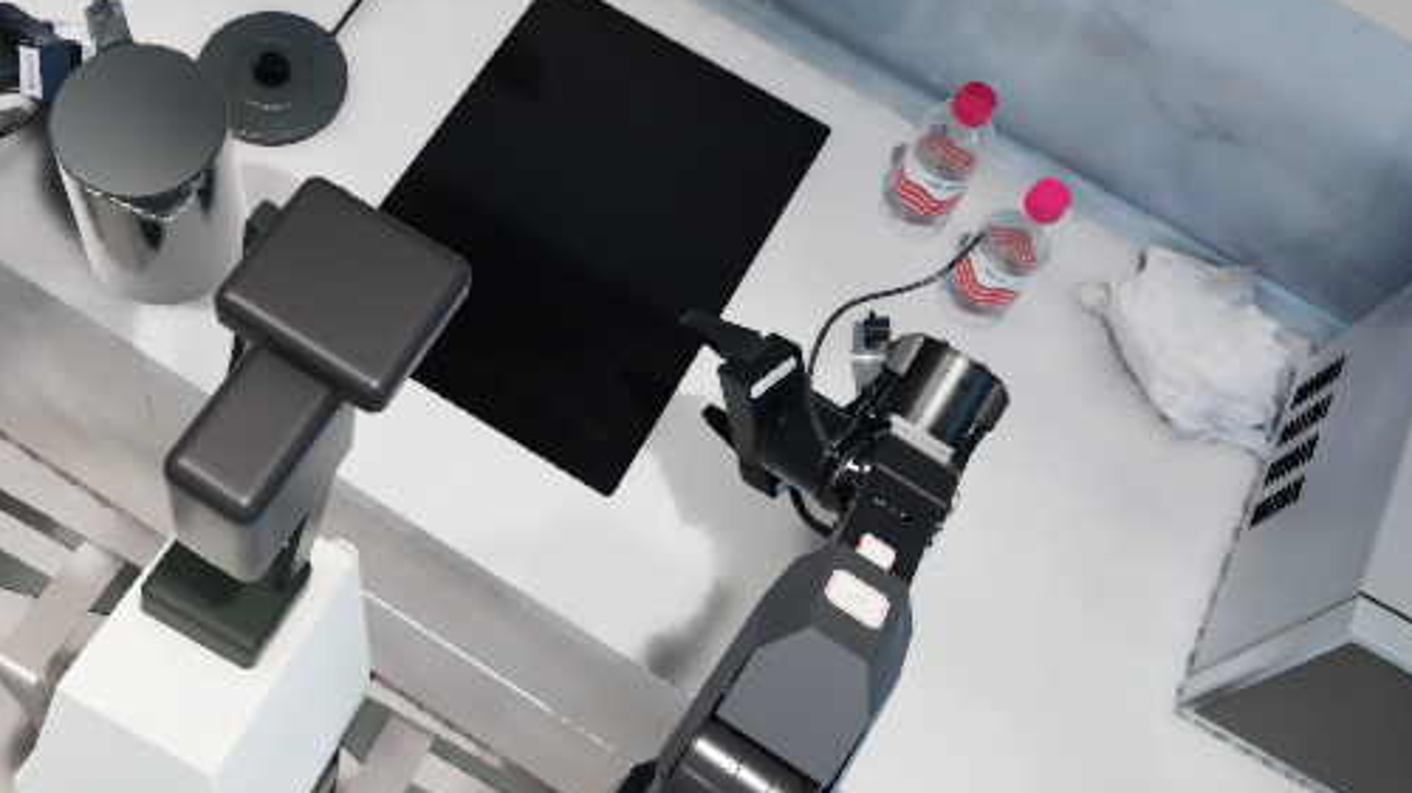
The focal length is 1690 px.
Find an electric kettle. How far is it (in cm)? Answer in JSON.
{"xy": [179, 170], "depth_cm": 125.9}
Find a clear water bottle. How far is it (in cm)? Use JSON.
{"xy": [1023, 241], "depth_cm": 139.1}
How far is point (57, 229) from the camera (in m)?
1.48
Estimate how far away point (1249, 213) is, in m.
1.49
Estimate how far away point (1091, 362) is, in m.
1.53
